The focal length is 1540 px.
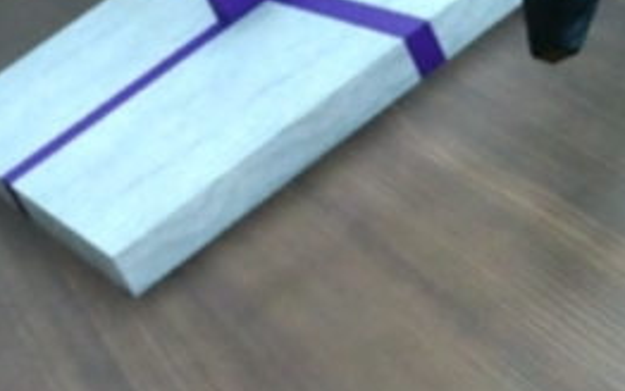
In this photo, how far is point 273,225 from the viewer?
581mm

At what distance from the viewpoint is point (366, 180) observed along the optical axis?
0.579 m

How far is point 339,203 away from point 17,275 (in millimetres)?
149

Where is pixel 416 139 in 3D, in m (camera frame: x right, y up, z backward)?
(0.039, 0.021, -0.587)

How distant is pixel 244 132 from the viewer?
60.5 cm

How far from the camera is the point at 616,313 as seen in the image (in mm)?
460

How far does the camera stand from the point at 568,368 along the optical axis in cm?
44.9

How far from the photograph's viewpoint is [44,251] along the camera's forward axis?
64.2 cm

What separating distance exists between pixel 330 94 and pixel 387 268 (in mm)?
100

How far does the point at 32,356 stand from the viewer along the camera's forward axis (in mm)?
578

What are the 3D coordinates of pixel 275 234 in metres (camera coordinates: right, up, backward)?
(-0.014, -0.015, -0.575)

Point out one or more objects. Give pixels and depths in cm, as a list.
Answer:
- lid (153, 144): 63.1 cm

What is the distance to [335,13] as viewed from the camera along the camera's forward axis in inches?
25.94
